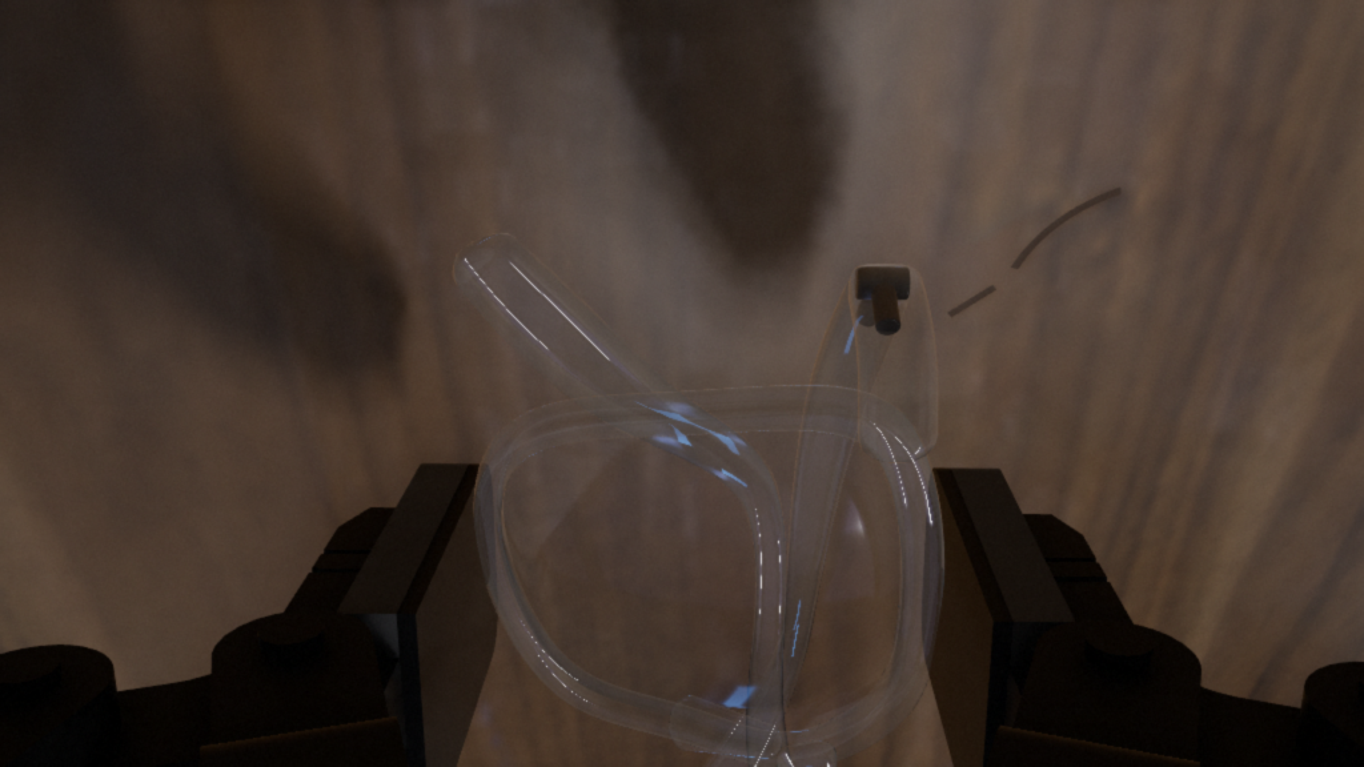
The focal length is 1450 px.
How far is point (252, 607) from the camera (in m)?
0.197
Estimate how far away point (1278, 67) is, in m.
0.168
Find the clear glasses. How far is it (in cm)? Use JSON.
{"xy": [801, 504], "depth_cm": 13.7}
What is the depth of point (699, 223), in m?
0.166
